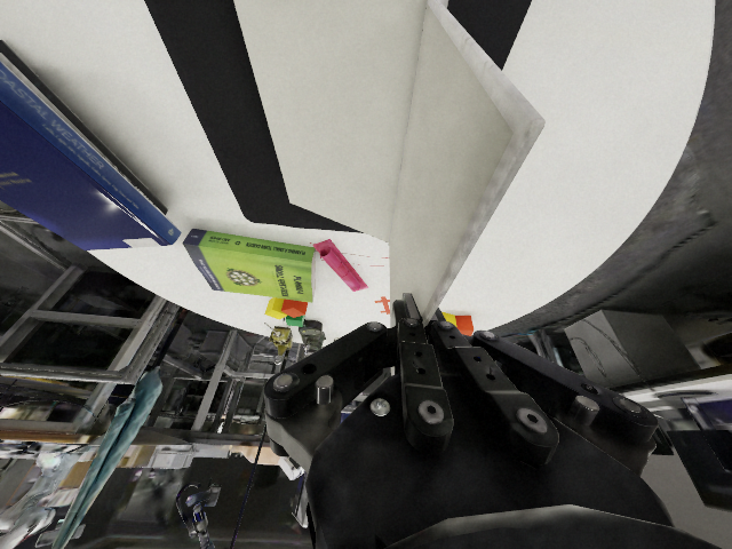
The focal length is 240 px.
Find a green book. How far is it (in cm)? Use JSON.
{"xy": [238, 259], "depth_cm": 50.4}
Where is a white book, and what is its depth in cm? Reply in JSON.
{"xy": [394, 117], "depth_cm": 21.7}
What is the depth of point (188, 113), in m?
0.320
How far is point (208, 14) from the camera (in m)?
0.242
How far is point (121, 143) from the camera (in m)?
0.358
